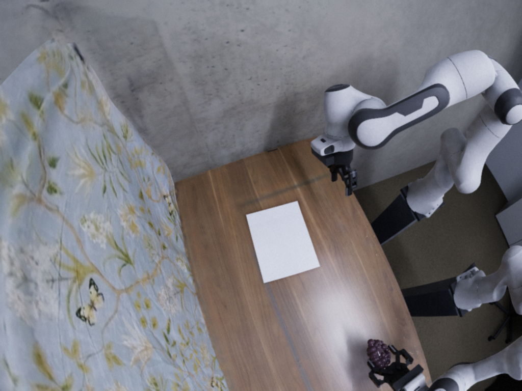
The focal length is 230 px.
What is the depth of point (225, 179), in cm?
100.5
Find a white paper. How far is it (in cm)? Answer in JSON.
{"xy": [269, 242], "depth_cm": 85.8}
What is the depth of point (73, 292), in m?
0.25
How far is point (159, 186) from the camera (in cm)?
79.1
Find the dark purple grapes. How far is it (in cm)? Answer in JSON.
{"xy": [376, 346], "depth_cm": 52.6}
